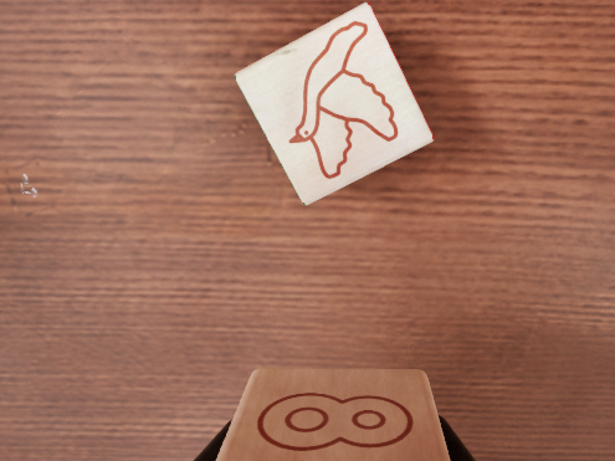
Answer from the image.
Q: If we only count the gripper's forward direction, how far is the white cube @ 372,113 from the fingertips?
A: approx. 0.036 metres
